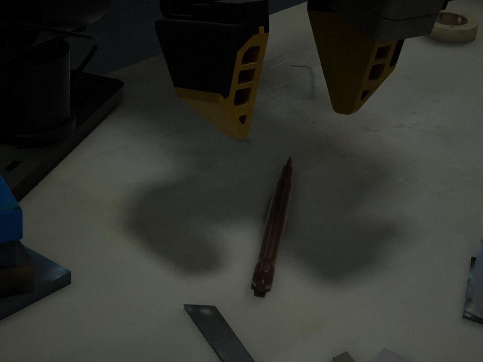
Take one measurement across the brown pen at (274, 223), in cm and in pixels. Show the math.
Real size ≈ 1.2 cm
Opposite edges: (265, 221), (284, 226)
Apparent size = sqrt((284 - 265)^2 + (226 - 221)^2) = 20 px
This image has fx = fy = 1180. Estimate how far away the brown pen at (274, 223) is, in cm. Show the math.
Distance from the camera = focal length * real size / apparent size = 1180 * 1.2 / 20 = 70.8 cm
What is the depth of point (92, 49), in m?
0.840
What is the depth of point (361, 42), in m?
0.652
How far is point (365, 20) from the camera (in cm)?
55.1
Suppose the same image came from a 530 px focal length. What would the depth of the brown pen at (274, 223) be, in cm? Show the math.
Distance from the camera = focal length * real size / apparent size = 530 * 1.2 / 20 = 31.8 cm
